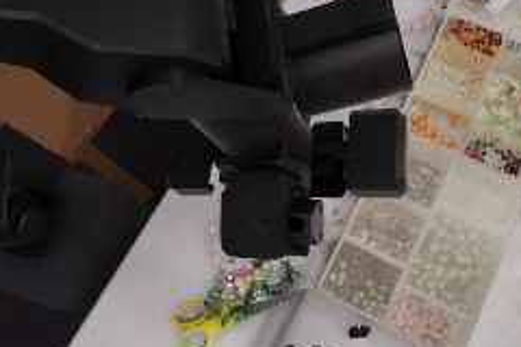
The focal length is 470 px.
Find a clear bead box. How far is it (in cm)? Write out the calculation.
Location: (385, 270)
Edges: (386, 328), (468, 160)
Size in pixels = √((468 − 386)² + (328 − 160)²) = 187 px
Physical size ≈ 17.4 cm
Distance = focal length × physical size / size in pixels = 470 × 17.4 / 187 = 43.7 cm
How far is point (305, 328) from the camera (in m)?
0.451
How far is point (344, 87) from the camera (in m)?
0.238
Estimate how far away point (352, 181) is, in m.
0.322
